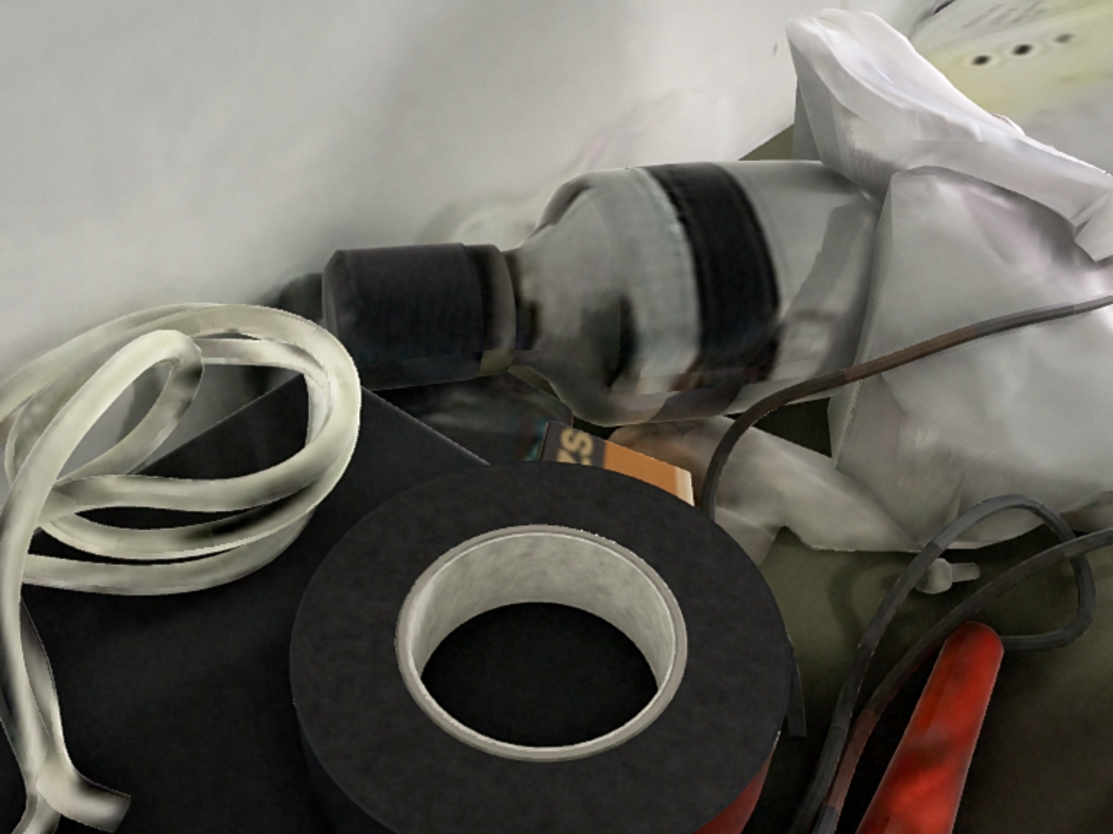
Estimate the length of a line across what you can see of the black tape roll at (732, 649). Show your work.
True size ≈ 8.0 cm
Edges: (289, 647), (789, 647)
Size in the image = 789 − 289 = 500 px
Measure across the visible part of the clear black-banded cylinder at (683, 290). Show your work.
True size ≈ 9.7 cm
Edges: (514, 305), (870, 275)
Size in the image = √((870 − 514)² + (305 − 275)²) = 357 px
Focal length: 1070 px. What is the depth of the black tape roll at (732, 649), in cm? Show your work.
Depth = focal length × true size ÷ size in the image = 1070 × 8.0 ÷ 500 = 17.1 cm
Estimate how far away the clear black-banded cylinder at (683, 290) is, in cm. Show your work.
Depth = focal length × true size ÷ size in the image = 1070 × 9.7 ÷ 357 = 29.1 cm
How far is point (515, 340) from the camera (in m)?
0.277
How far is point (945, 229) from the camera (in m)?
0.272
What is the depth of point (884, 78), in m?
0.290
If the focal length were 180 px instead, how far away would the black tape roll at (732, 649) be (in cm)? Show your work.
Depth = focal length × true size ÷ size in the image = 180 × 8.0 ÷ 500 = 2.9 cm
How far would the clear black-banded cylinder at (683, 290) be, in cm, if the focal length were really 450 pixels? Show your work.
Depth = focal length × true size ÷ size in the image = 450 × 9.7 ÷ 357 = 12.2 cm
